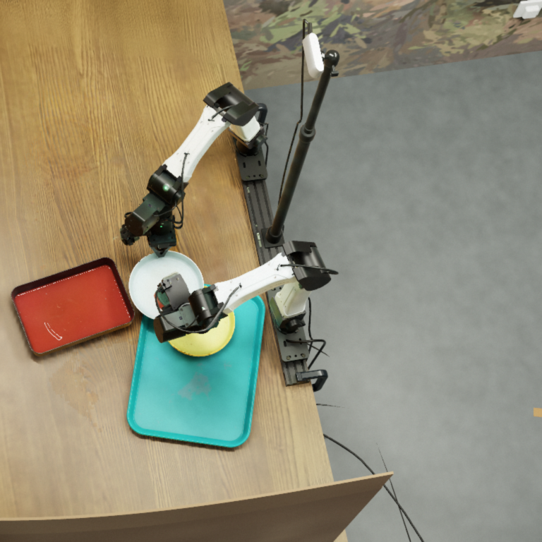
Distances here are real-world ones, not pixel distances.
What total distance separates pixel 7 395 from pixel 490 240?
181.5 centimetres

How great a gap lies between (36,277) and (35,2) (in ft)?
2.643

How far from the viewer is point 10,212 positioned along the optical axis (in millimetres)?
3355

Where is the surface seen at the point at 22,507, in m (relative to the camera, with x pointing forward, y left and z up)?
(3.081, 0.579, -0.550)

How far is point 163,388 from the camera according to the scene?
322.9cm

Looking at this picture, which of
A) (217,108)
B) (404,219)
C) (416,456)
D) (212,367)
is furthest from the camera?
(404,219)

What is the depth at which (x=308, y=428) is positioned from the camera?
10.636 ft

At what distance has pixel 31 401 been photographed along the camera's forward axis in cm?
317.8

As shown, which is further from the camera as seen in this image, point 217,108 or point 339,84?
point 339,84

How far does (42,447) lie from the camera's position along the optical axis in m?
3.140

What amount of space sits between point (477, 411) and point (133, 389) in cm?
132.5

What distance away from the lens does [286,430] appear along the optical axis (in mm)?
3233

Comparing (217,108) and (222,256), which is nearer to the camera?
(217,108)

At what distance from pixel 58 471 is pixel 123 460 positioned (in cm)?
15.6

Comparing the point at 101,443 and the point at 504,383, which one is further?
the point at 504,383

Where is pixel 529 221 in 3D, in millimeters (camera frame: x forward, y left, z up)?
(4367, -854, 162)

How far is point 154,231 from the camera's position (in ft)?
10.446

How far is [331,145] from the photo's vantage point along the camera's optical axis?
4379 millimetres

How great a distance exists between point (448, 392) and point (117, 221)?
4.231 feet

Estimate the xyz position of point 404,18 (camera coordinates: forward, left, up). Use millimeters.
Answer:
(4213, -426, 803)

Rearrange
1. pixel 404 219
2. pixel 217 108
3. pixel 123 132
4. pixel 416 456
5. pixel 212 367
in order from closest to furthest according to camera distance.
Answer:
pixel 217 108, pixel 212 367, pixel 123 132, pixel 416 456, pixel 404 219

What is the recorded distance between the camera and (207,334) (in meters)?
3.288

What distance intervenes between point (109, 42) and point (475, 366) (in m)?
1.526
